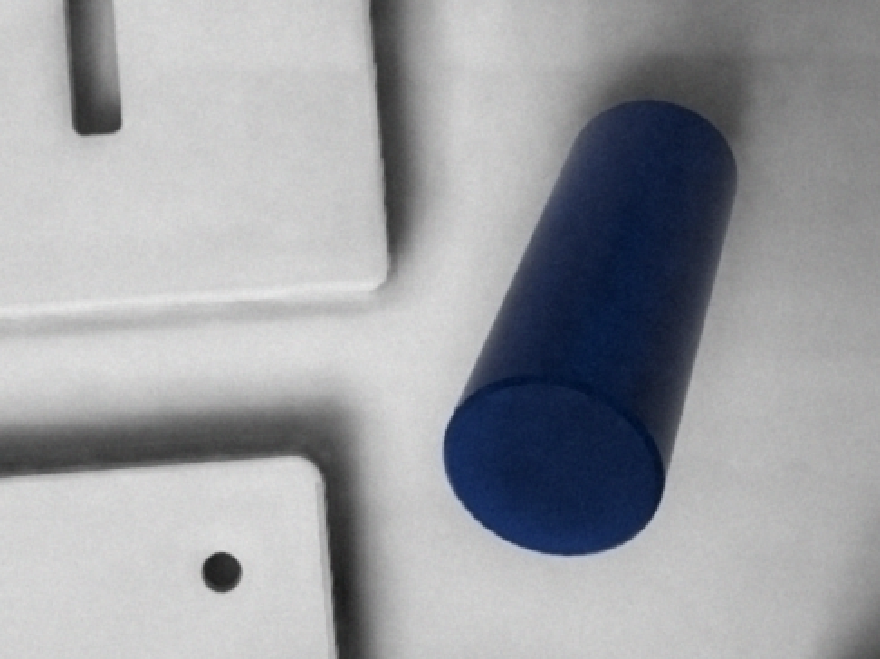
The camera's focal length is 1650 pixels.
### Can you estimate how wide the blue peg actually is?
1.5 cm.

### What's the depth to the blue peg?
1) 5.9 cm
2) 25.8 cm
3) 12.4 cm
3) 12.4 cm

